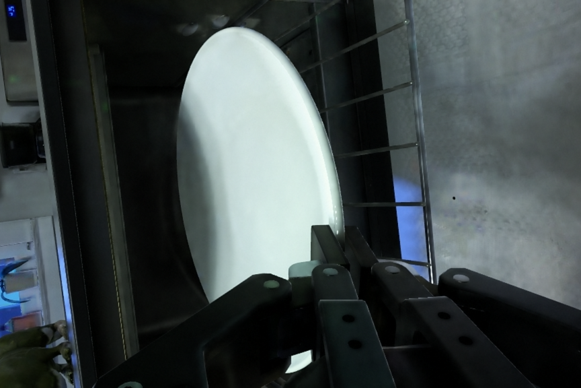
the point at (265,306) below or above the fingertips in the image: below
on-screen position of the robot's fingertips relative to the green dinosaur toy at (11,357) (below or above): above
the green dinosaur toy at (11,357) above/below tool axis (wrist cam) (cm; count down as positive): 12
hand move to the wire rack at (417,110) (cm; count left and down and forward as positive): [-3, -5, 1]
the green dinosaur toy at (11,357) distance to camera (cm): 29
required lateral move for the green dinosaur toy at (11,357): left
